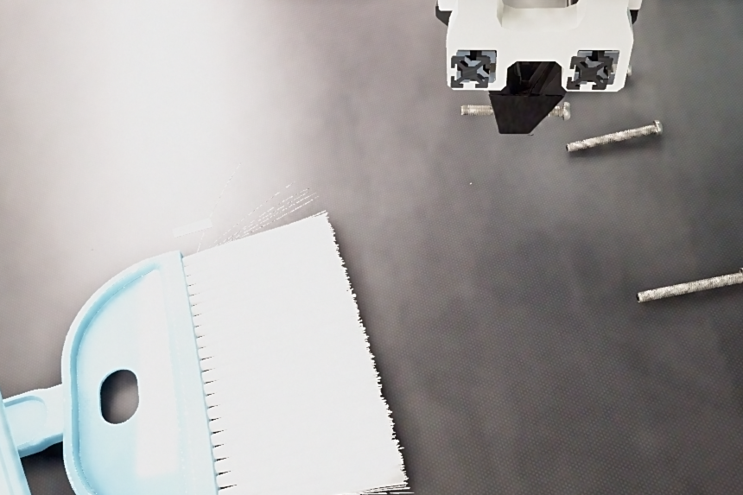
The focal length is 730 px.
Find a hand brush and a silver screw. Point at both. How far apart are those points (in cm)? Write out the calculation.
Hand brush: pixel (307, 444), depth: about 26.4 cm
Silver screw: pixel (658, 130), depth: about 32.8 cm
Gap across the image: about 19.7 cm
Depth gap = 32.8 - 26.4 = 6.4 cm
Total distance = sqrt(gap across the image^2 + depth gap^2) = sqrt(19.7^2 + 6.4^2) = 20.7 cm
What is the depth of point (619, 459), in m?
0.252
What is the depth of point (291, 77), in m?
0.394
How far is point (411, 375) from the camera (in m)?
0.282
